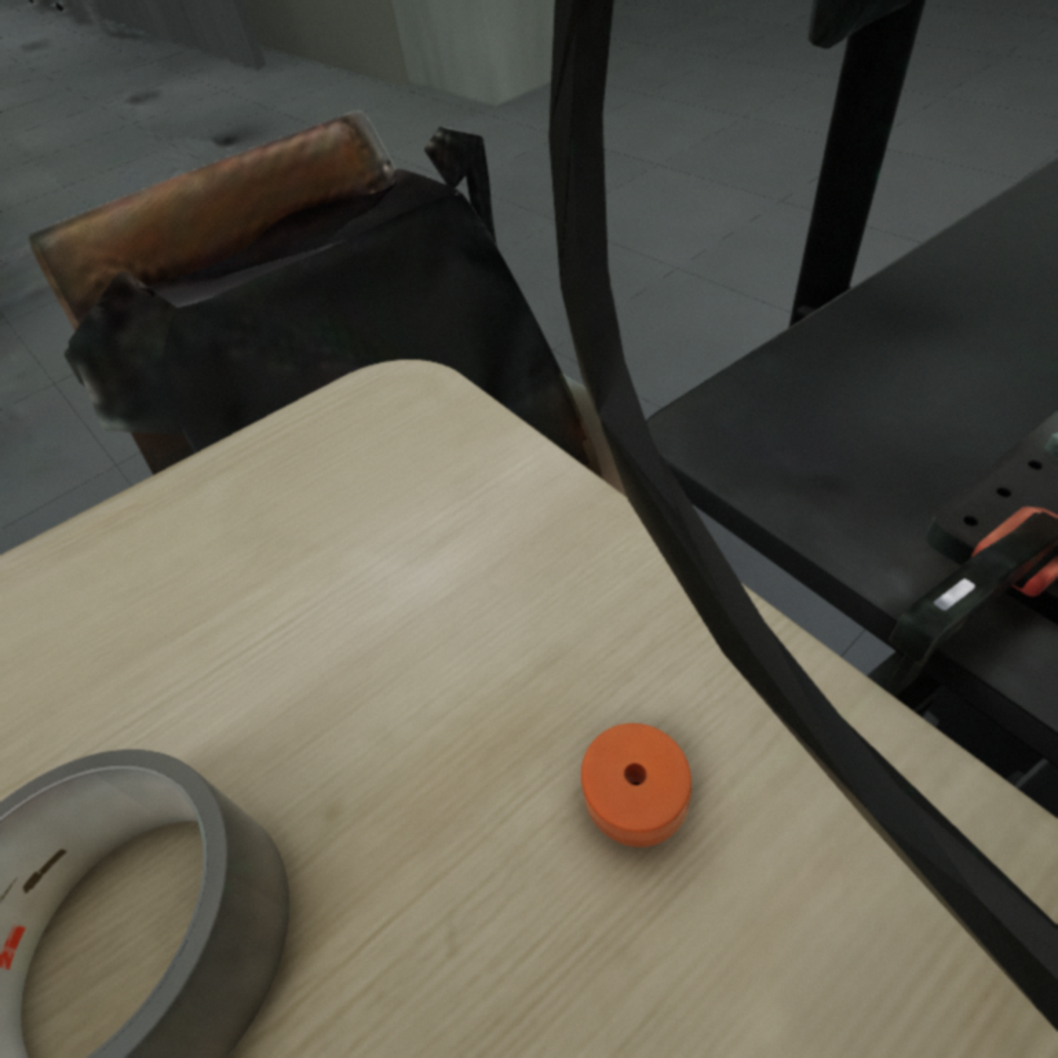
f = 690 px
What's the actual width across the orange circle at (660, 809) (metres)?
0.035 m
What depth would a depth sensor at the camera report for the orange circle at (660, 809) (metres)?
0.218 m
